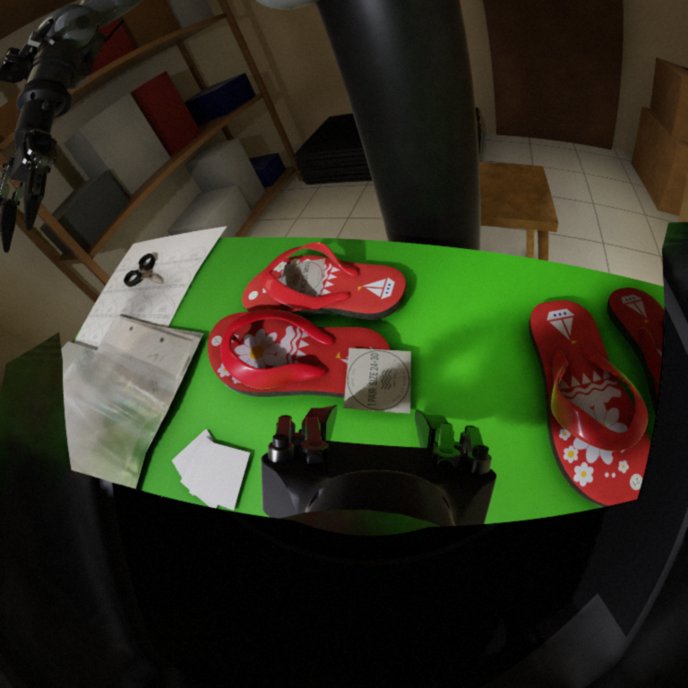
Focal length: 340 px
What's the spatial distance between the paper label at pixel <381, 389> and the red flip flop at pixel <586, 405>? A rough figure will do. 15 centimeters
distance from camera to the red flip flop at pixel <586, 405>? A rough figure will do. 19 centimeters
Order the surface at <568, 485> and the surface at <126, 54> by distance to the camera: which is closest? The surface at <568, 485>
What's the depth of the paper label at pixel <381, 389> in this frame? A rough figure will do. 25 centimeters
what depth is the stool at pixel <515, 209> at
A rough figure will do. 76 centimeters
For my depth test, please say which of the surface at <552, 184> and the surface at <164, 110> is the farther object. The surface at <552, 184>
